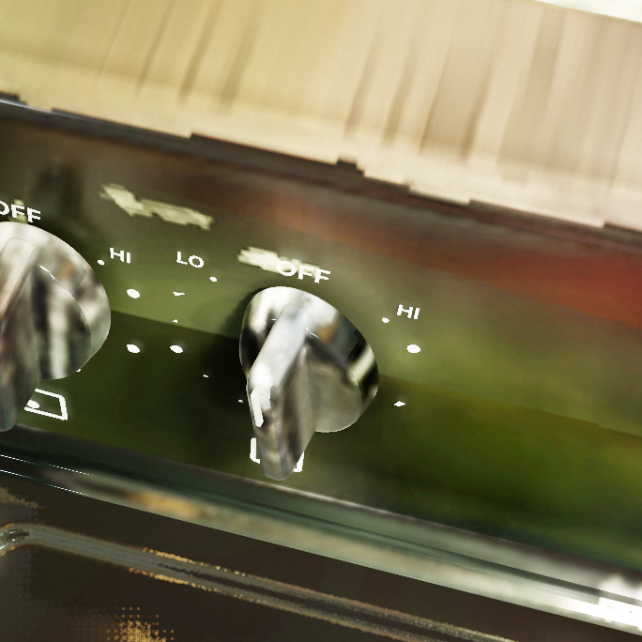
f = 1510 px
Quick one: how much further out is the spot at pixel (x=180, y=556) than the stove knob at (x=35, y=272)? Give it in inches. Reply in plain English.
Behind the stove knob at (x=35, y=272), at a greater camera distance, sits the spot at pixel (x=180, y=556), by 8.6 inches.
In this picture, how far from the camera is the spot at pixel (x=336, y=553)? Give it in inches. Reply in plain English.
The spot at pixel (x=336, y=553) sits 23.5 inches from the camera.
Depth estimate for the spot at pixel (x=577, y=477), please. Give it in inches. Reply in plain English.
Along the camera's viewing axis, the spot at pixel (x=577, y=477) is 16.3 inches out.
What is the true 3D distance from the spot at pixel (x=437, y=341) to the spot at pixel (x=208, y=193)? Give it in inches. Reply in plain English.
The direct distance between the spot at pixel (x=437, y=341) and the spot at pixel (x=208, y=193) works out to 2.8 inches.
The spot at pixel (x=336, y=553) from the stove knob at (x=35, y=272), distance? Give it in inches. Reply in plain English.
distance from the spot at pixel (x=336, y=553) to the stove knob at (x=35, y=272) is roughly 10.0 inches
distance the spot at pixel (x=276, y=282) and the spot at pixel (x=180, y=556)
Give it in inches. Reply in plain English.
As the crow flies, the spot at pixel (x=276, y=282) to the spot at pixel (x=180, y=556) is 9.6 inches.
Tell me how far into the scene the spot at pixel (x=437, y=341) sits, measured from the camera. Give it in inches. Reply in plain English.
From the look of it, the spot at pixel (x=437, y=341) is 15.1 inches from the camera.
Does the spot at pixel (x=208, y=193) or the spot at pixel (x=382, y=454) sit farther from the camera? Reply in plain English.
Between the spot at pixel (x=208, y=193) and the spot at pixel (x=382, y=454), the object deeper in the scene is the spot at pixel (x=382, y=454).
